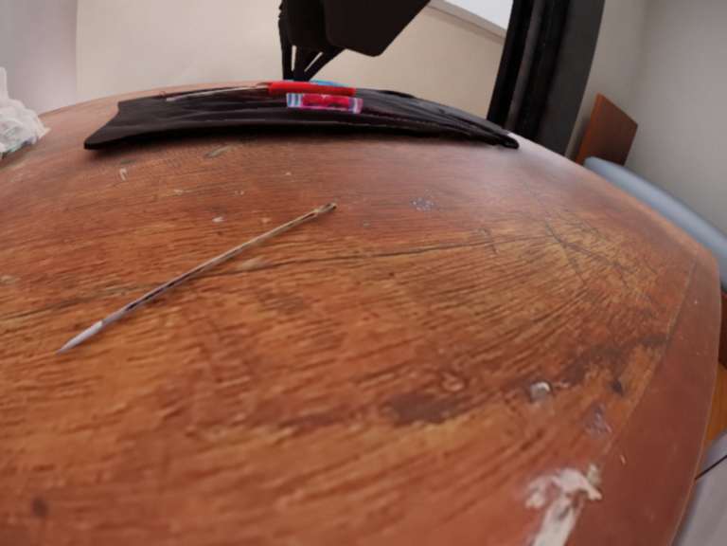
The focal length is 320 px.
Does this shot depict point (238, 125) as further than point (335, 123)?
No

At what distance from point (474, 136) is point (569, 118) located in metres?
0.295

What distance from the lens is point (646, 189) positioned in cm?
120.6

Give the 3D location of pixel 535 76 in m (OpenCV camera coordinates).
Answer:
(0.236, -0.269, 0.344)

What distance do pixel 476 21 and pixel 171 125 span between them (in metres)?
1.156

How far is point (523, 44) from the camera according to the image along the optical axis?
0.339 m

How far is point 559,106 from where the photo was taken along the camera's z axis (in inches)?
13.78

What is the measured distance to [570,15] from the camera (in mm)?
263

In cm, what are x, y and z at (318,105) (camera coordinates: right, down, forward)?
(-2.9, -10.7, 18.8)

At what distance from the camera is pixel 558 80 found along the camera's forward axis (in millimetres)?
320

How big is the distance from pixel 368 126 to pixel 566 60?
0.352m

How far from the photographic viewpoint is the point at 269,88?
24.7 centimetres

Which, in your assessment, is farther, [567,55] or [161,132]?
[567,55]

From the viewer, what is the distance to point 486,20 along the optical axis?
2.759 feet

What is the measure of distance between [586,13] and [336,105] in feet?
1.351

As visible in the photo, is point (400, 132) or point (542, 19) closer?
point (400, 132)

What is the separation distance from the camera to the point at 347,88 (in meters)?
0.280

